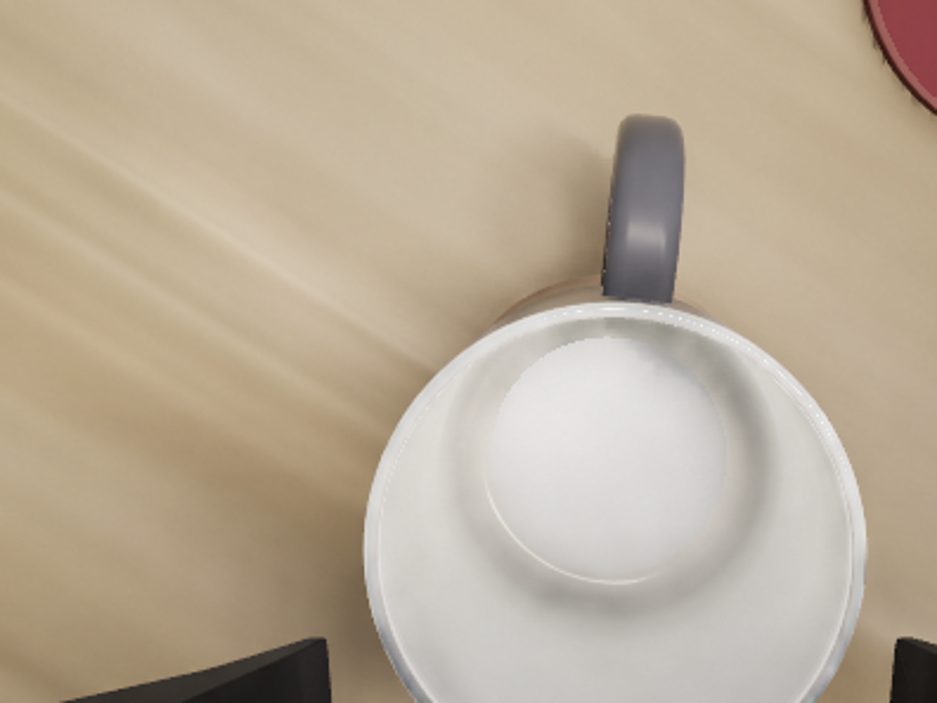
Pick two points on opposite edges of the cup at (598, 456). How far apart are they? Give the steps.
Real span ≈ 7.7 cm
Opposite edges: (459, 353), (849, 643)
Span in the image = √((849 - 459)² + (643 - 353)²) = 486 px
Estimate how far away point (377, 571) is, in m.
0.175
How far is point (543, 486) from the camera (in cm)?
25.8
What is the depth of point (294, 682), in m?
0.156
